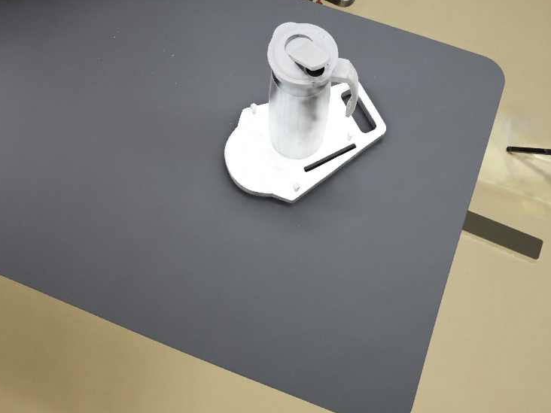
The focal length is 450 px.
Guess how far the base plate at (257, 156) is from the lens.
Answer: Approx. 30 in.
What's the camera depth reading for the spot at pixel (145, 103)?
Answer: Approx. 32 in.
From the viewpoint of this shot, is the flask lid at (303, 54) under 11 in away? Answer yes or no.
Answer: No.
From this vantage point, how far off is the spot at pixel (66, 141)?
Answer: Approx. 31 in.
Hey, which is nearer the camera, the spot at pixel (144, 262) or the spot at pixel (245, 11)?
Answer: The spot at pixel (144, 262).
